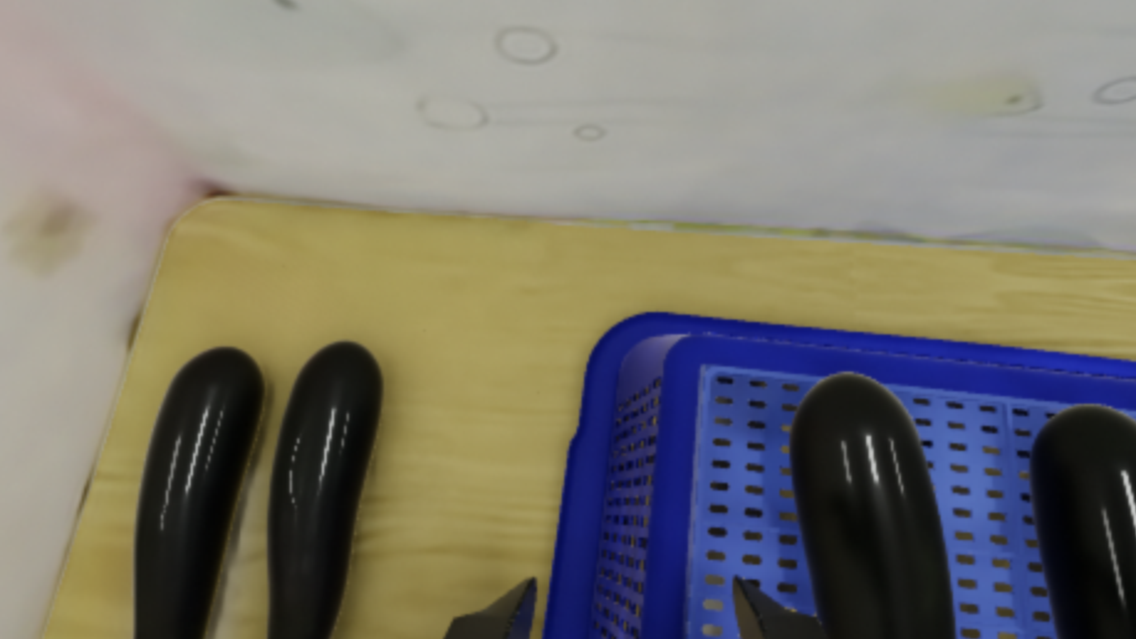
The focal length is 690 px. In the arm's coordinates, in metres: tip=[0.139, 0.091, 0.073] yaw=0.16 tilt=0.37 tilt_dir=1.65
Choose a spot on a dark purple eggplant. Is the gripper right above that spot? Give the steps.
Dark purple eggplant: at (1090, 528)
Going straight down, the gripper lands at: (627, 567)
Error right in the image ≈ 0.132 m
Error up in the image ≈ 0.014 m
Image right, in the arm's axes = (cos(yaw), sin(yaw)) = (cos(0.16), sin(0.16)) = (0.987, 0.159)
Image up, in the arm's axes = (-sin(yaw), cos(yaw)) = (-0.159, 0.987)
Move = error right · image right + error up · image up = 0.132 · (0.987, 0.159) + 0.014 · (-0.159, 0.987) = (0.128, 0.035) m
New position = tip + move = (0.139, 0.091) + (0.128, 0.035) = (0.267, 0.126) m
Length of the move = √(0.128² + 0.035²) = 0.133 m
Lined up (within 0.02 m)? 0.133 ≥ 0.02, so no
